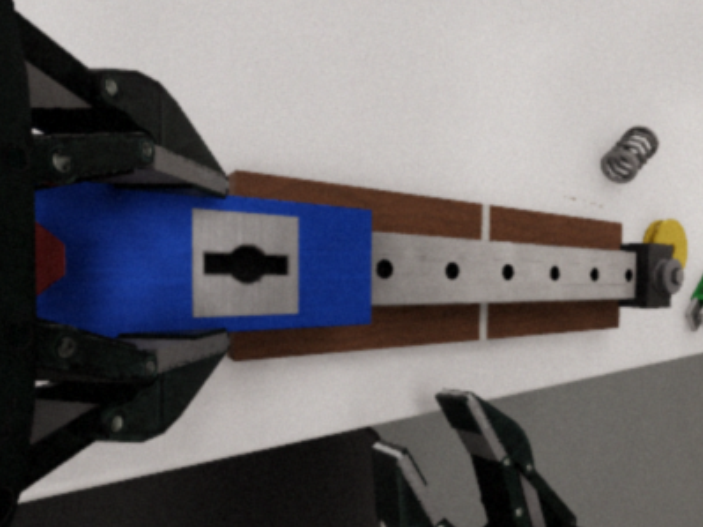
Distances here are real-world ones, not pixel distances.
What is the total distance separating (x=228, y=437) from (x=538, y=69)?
0.31 m

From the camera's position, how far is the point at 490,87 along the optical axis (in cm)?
31.0

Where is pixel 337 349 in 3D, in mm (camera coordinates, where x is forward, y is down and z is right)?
(241, 44, -4)

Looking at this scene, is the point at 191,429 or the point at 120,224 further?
the point at 191,429

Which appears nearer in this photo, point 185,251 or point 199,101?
point 185,251

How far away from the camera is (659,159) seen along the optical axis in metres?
0.41

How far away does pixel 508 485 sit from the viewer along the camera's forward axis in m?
0.22

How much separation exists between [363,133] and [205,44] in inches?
3.30

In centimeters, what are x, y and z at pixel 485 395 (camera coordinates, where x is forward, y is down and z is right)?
(30.7, 8.9, 9.3)

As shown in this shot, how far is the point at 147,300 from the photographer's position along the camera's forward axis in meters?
0.15

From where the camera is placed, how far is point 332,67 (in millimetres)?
260

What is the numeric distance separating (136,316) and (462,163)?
0.21 metres

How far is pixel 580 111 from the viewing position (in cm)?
35.3

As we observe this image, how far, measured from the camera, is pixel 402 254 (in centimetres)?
21.3

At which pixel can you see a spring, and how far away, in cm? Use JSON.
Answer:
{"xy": [652, 138], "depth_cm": 35.2}

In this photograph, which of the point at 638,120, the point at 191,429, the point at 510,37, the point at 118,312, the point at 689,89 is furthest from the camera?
the point at 689,89

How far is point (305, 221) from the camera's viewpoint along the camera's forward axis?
17.3 centimetres

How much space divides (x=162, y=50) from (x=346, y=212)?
114 millimetres
